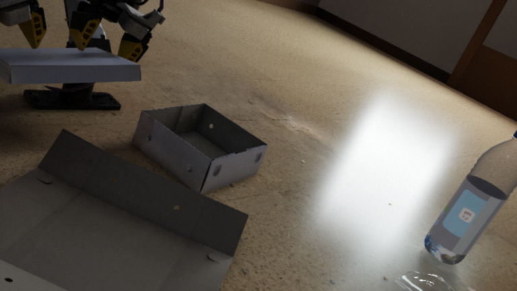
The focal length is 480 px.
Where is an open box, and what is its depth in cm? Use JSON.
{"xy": [189, 126], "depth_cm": 113.0}
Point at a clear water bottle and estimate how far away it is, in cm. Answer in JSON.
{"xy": [486, 178], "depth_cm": 95.9}
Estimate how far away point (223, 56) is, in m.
1.869
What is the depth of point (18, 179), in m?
0.730
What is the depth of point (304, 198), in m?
1.068
